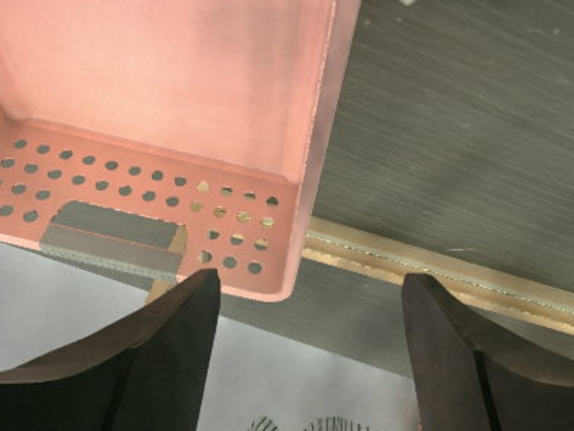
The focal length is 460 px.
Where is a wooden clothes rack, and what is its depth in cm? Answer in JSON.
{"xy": [325, 245], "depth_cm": 41.6}
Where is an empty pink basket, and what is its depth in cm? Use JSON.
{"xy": [56, 59], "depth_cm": 25.8}
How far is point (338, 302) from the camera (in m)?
0.561
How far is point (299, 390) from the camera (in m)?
0.691
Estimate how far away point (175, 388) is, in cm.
10.7
